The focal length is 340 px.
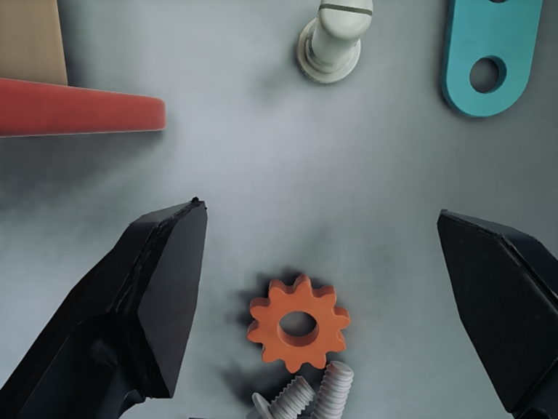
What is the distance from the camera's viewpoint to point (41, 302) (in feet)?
0.623

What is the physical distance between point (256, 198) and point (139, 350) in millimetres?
114

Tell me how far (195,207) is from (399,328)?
0.143 m

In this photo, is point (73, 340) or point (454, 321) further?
point (454, 321)

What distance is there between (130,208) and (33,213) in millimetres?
52

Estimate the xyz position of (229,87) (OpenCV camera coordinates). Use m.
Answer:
(-0.023, -0.056, 0.156)

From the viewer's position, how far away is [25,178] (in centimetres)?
17.2

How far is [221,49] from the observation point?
0.152 meters

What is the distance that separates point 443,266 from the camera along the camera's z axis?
0.174m

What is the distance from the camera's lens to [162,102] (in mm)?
134

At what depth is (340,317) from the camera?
174mm

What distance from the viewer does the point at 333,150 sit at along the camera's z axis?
162 millimetres

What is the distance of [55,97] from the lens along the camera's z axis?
0.085m

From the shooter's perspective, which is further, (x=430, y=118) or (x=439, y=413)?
(x=439, y=413)

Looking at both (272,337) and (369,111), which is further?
(272,337)

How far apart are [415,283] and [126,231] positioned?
15.2 cm

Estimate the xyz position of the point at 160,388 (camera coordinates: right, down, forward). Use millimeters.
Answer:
(-24, 36, 68)

